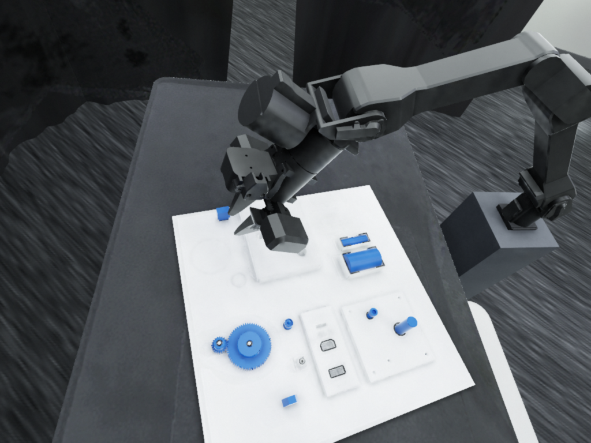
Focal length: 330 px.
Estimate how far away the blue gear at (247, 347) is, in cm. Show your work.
True size ≈ 6.2 cm
Edge pixels: (242, 369), (254, 323)
Size in the image = √((254 - 242)² + (369 - 323)²) = 48 px
Distance from the camera = focal length × true size / size in the image = 330 × 6.2 / 48 = 42.6 cm
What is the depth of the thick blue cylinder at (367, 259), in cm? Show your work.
True size ≈ 6.0 cm
Edge pixels: (346, 264), (381, 256)
Size in the image = √((381 - 346)² + (264 - 256)²) = 36 px
Distance from the camera = focal length × true size / size in the image = 330 × 6.0 / 36 = 55.0 cm
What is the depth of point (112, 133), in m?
1.610
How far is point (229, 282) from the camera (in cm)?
51.0
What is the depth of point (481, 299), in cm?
143.4
